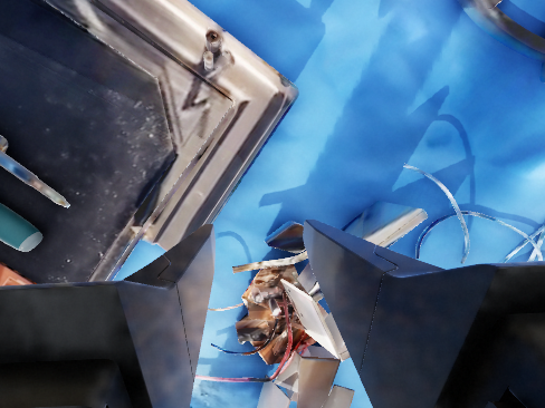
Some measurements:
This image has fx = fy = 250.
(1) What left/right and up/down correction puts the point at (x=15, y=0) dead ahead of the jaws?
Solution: Left: 129 millimetres, then up: 104 millimetres
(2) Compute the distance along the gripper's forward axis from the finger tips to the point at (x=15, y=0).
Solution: 75 millimetres
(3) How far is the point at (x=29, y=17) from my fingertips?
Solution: 172 millimetres
